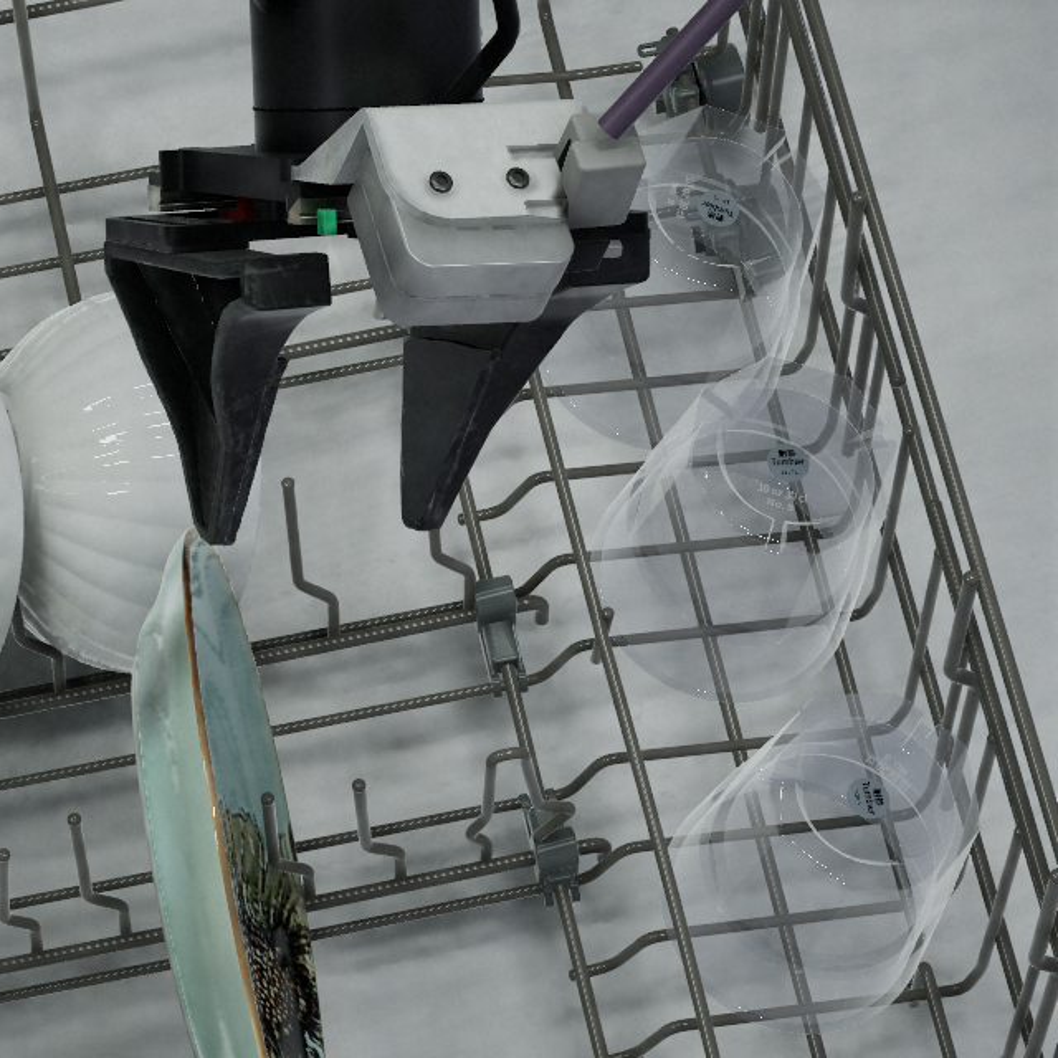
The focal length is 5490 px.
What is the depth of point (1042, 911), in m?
1.48
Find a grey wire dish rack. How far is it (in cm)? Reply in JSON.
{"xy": [693, 86], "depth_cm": 179.0}
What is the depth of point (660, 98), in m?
1.81
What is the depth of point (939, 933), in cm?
171.6
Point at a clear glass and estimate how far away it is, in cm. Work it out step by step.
Location: (757, 511)
Edge pixels: (625, 487), (866, 569)
Size in pixels = √((866 - 625)² + (569 - 487)²) = 255 px
Physical size ≈ 8.0 cm
Depth = focal length × physical size / size in pixels = 5490 × 8.0 / 255 = 172.2 cm
